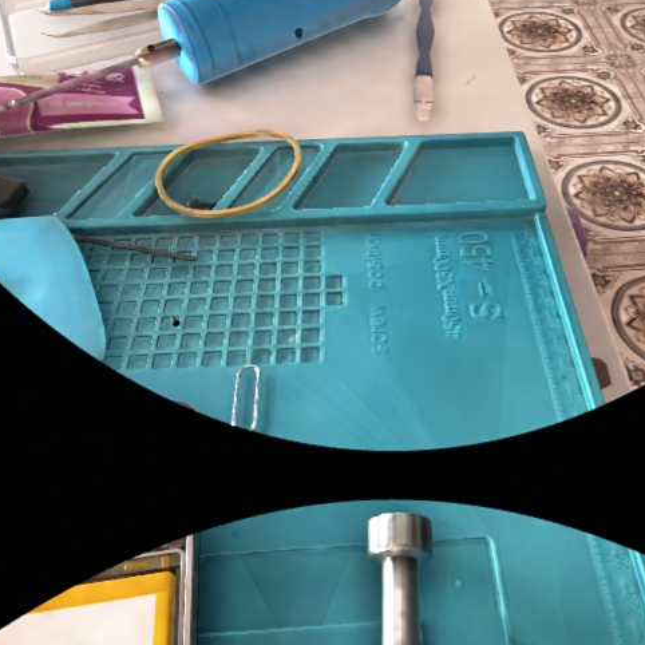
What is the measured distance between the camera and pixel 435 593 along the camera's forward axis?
0.451 feet

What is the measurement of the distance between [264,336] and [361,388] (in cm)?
4.0

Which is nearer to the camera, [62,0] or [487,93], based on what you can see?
[487,93]

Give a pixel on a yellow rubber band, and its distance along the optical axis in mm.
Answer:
(161,169), 245 mm

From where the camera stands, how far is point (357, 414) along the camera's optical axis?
17.3 cm

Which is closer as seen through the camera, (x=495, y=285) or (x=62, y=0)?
(x=495, y=285)

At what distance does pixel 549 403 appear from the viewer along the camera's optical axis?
0.554 feet

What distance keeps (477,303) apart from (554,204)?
0.220 feet

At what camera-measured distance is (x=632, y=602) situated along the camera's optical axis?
129 mm

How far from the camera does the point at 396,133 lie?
0.887ft

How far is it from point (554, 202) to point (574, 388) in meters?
0.09

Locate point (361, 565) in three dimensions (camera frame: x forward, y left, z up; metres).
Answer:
(0.144, -0.010, -0.064)

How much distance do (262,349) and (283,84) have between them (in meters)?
0.17

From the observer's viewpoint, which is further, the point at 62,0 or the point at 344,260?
the point at 62,0

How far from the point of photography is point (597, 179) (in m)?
1.42

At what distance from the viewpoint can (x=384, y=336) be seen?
0.19m

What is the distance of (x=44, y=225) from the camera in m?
0.23

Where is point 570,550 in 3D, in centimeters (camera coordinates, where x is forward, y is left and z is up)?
(13.9, -6.5, -6.0)

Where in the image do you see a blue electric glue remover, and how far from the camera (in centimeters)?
[285, 14], 29.6 centimeters
